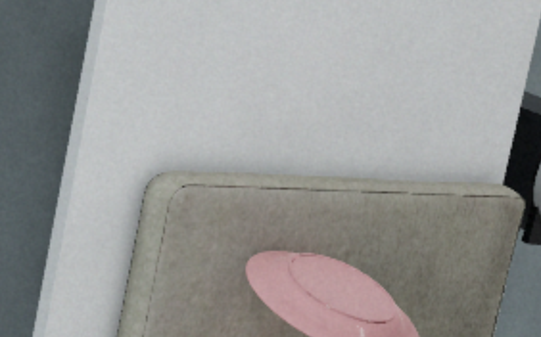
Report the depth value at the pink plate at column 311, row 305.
The camera is 2.52 m from the pink plate at column 311, row 305.

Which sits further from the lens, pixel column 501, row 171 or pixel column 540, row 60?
Pixel column 540, row 60 is farther.

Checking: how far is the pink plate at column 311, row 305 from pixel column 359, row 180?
Somewhere around 0.24 m.

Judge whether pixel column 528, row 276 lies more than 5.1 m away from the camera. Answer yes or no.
No.

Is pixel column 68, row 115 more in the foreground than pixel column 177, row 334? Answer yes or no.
No.

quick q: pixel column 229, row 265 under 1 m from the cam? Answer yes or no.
No.

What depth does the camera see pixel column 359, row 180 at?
The depth is 2.71 m.

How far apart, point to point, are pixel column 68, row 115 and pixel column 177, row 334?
About 0.85 m.

